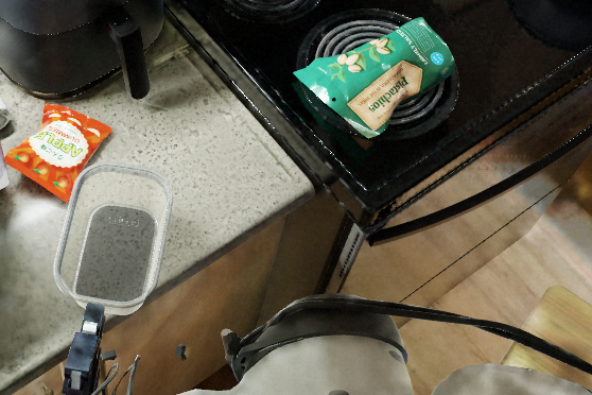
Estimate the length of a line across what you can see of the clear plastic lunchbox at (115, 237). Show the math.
Actual size ≈ 13.0 cm
Endpoints: (62, 227), (164, 247)
Size in pixels = √((164 - 62)² + (247 - 227)²) = 104 px
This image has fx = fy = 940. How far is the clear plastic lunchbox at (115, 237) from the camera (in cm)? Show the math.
Distance from the camera = focal length · actual size / size in pixels = 940 · 13.0 / 104 = 117.5 cm
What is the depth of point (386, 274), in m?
1.552
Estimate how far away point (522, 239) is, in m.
2.235
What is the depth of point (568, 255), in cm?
221.6
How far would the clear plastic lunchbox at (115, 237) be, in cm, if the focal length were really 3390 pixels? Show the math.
Distance from the camera = focal length · actual size / size in pixels = 3390 · 13.0 / 104 = 423.8 cm
